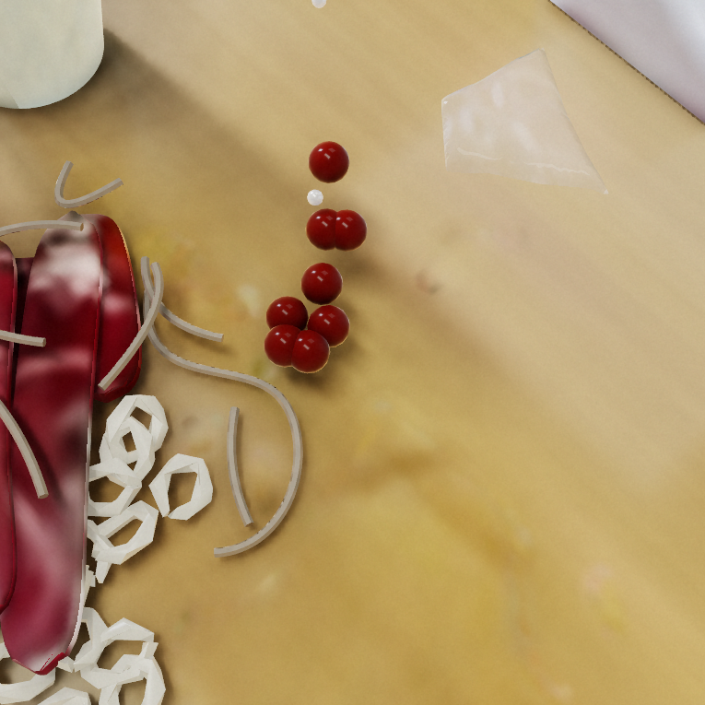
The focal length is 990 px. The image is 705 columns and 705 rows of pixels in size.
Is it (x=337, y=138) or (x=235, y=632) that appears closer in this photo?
(x=235, y=632)

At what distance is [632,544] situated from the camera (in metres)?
0.244

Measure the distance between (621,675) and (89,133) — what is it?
212mm

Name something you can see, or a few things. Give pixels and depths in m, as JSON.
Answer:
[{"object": "translucent plastic bag", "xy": [494, 135], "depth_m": 0.290}, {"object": "red beads", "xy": [319, 287], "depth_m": 0.249}, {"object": "white chain links", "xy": [141, 666], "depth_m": 0.224}]

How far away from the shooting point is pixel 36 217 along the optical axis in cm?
28.7

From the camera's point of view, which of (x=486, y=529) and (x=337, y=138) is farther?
(x=337, y=138)

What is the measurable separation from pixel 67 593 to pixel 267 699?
0.052 m

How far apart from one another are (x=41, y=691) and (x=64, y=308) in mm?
95

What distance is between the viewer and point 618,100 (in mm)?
306

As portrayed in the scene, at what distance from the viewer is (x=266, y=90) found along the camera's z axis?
0.308m

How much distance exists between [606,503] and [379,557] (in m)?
0.059

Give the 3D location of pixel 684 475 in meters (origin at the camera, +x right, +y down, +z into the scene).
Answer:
(0.084, 0.031, 0.252)

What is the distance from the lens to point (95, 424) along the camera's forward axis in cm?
25.8

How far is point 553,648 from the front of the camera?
23.3 centimetres

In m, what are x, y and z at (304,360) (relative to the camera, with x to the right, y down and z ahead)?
(-0.012, 0.002, 0.244)

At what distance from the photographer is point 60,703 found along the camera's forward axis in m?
0.223

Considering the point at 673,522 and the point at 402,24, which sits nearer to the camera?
the point at 673,522

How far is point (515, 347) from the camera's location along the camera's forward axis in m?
0.268
